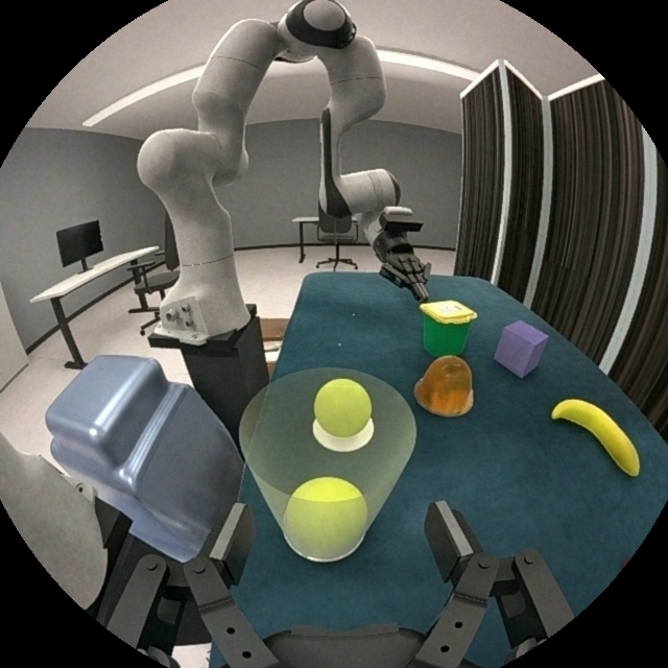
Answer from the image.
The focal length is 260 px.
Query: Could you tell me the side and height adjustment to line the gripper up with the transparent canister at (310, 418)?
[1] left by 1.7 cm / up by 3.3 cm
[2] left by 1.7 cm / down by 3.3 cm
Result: [1] left by 1.7 cm / up by 3.3 cm
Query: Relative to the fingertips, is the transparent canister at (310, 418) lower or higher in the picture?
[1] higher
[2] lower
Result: [1] higher
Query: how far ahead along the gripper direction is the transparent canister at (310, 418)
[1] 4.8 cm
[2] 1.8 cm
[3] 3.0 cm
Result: [1] 4.8 cm
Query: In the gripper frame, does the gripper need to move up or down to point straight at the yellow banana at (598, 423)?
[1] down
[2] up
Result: [1] down
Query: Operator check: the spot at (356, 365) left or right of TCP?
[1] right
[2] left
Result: [1] right
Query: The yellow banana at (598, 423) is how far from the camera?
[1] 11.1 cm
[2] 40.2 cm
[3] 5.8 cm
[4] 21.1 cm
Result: [4] 21.1 cm
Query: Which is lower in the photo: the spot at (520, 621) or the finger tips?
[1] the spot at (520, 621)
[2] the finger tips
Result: [1] the spot at (520, 621)
